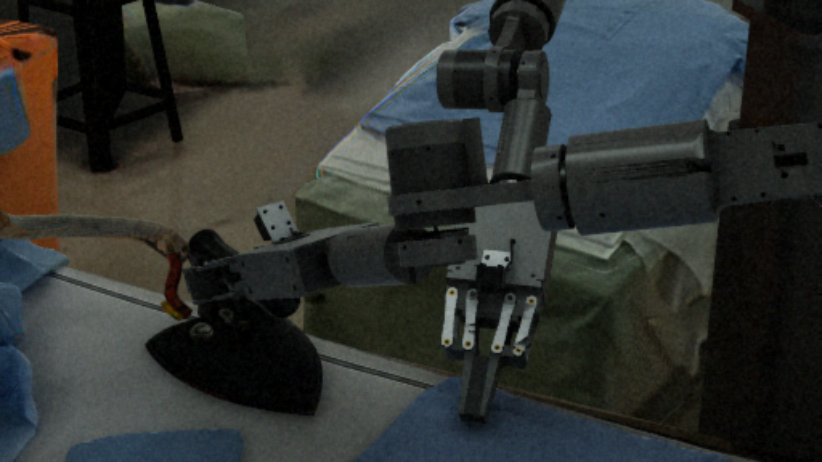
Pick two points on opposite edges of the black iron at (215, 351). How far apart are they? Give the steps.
True size ≈ 17.1 cm
Edges: (146, 347), (319, 358)
Size in pixels = √((319 - 146)² + (358 - 347)²) = 173 px
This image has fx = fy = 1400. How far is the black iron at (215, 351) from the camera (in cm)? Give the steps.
Distance from the camera = focal length · true size / size in pixels = 1400 · 17.1 / 173 = 138.4 cm
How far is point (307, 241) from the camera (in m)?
1.149
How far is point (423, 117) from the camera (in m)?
2.427
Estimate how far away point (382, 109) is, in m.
2.479
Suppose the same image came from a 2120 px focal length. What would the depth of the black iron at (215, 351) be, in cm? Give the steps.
Distance from the camera = focal length · true size / size in pixels = 2120 · 17.1 / 173 = 209.5 cm
